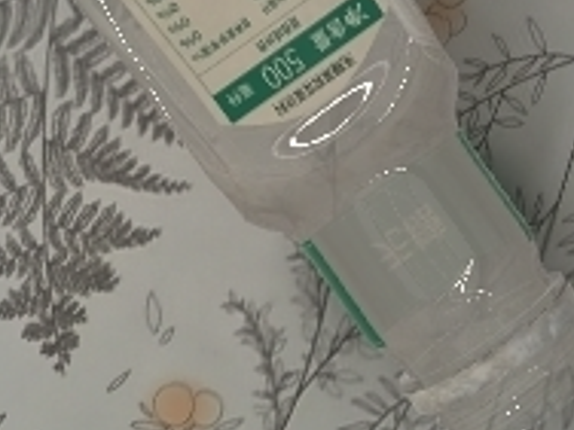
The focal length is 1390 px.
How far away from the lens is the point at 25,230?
0.327 m

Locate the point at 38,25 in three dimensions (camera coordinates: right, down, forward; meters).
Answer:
(-0.059, -0.045, 0.326)

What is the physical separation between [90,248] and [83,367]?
0.028 m

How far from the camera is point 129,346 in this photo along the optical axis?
12.84 inches

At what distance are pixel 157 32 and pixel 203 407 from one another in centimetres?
9.9

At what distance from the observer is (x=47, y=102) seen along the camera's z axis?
326 millimetres

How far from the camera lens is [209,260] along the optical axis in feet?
1.064

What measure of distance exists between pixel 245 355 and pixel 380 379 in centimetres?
3.2

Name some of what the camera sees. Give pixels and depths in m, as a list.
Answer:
- clear bottle [459,297]: 0.275 m

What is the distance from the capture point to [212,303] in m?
0.325

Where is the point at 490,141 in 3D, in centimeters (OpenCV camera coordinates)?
(4.7, -1.7, 31.9)

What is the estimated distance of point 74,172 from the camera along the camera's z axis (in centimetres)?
32.6

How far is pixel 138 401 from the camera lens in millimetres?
326

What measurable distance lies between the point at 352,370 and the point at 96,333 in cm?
6.1

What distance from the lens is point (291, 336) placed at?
12.74 inches
